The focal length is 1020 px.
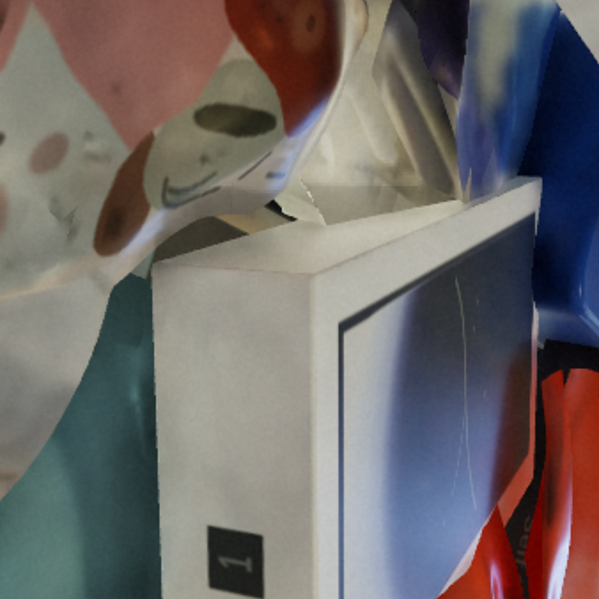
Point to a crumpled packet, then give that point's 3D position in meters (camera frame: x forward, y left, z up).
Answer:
(346, 171), at (0.209, -0.010, 0.026)

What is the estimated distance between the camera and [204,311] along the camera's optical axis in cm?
16.3

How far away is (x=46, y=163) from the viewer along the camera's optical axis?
142mm

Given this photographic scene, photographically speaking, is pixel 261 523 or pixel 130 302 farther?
pixel 130 302

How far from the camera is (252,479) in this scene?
165 mm

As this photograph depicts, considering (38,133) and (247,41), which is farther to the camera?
(247,41)

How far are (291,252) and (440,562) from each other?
3.73 inches

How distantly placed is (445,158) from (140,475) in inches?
3.78

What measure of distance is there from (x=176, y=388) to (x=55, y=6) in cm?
6.4

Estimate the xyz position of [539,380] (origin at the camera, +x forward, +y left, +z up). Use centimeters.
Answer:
(34.7, -8.2, -2.7)

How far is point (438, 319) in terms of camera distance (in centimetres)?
21.7

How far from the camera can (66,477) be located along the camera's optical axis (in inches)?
7.01

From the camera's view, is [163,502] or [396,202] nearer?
[163,502]

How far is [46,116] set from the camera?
140 millimetres

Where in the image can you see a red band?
(571, 592)

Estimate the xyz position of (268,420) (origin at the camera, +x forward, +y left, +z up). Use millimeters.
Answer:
(162, 5, -19)

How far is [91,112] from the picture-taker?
5.72 inches

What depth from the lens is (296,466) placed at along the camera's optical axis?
16.1 cm

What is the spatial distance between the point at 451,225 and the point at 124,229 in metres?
0.089

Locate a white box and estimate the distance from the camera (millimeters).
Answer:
[293,397], 159 millimeters
